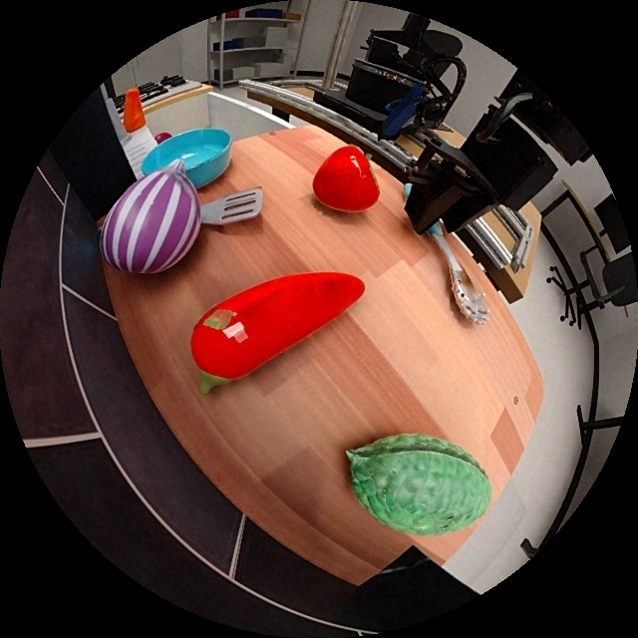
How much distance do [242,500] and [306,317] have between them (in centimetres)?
9.3

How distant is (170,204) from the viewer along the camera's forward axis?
0.237ft

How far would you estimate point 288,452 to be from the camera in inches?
3.47

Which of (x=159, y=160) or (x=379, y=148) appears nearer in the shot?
(x=159, y=160)

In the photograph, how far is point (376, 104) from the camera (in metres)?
0.19

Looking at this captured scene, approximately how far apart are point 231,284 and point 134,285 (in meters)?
0.06

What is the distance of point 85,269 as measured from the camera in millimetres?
69

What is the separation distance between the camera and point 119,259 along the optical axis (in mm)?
64

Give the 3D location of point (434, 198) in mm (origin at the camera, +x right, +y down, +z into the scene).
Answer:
(68, -71, 104)

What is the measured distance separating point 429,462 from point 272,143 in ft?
0.82

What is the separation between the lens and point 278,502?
3.08 inches

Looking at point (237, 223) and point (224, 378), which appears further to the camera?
point (237, 223)

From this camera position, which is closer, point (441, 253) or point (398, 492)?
point (398, 492)

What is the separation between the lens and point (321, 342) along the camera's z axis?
0.354ft

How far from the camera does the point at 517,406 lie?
0.397 feet

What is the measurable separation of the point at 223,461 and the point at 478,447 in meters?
0.16

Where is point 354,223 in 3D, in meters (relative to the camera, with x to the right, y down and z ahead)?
(0.024, -0.064, 0.138)
